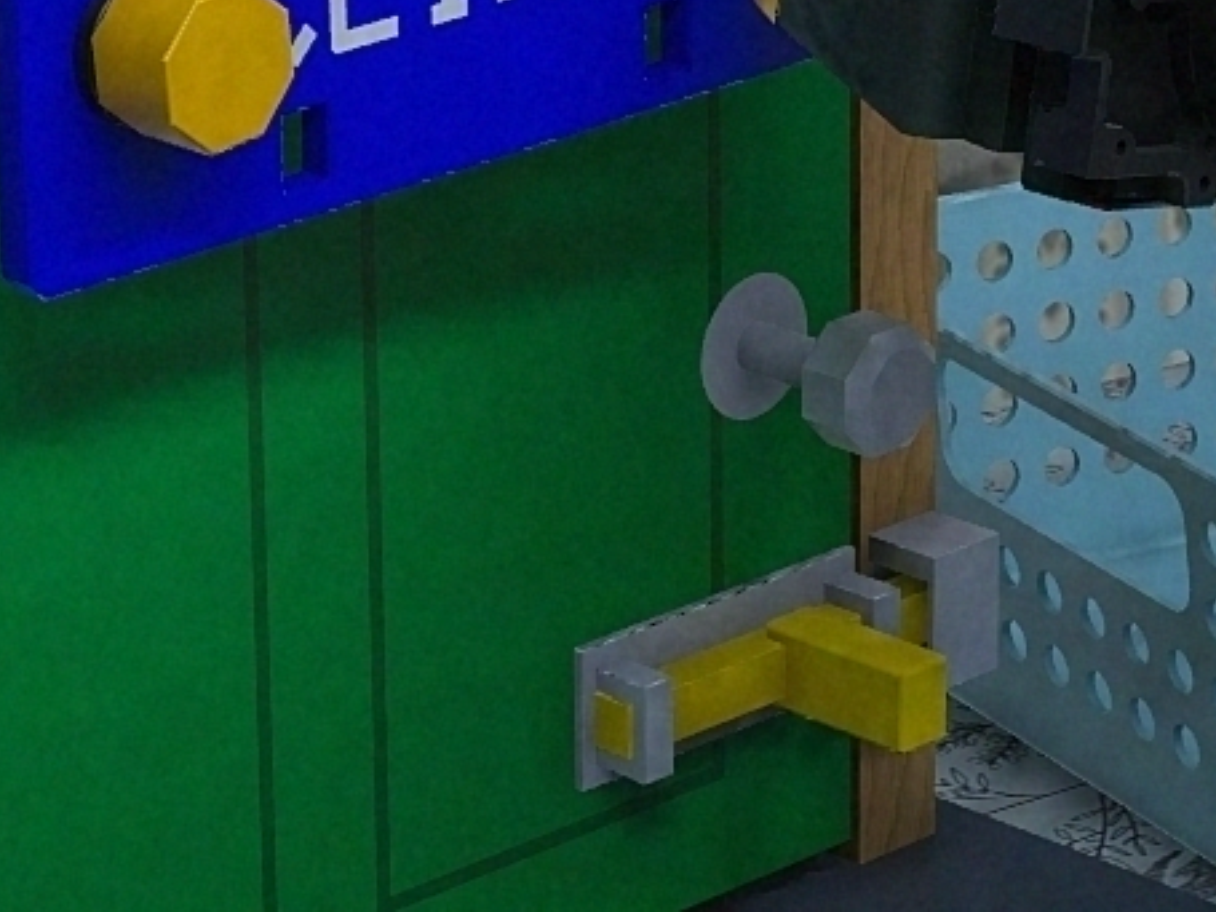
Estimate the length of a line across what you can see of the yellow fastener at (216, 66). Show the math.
Real size ≈ 2.8 cm
Endpoints: (107, 12), (280, 99)
Apparent size = sqrt((280 - 107)^2 + (99 - 12)^2) = 194 px
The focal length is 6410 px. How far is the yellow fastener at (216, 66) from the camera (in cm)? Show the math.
Depth = focal length * real size / apparent size = 6410 * 2.8 / 194 = 92.5 cm
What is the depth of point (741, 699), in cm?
110.2
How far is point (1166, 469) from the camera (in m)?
1.16
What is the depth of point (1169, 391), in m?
1.32
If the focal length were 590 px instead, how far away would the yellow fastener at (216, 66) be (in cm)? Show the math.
Depth = focal length * real size / apparent size = 590 * 2.8 / 194 = 8.5 cm
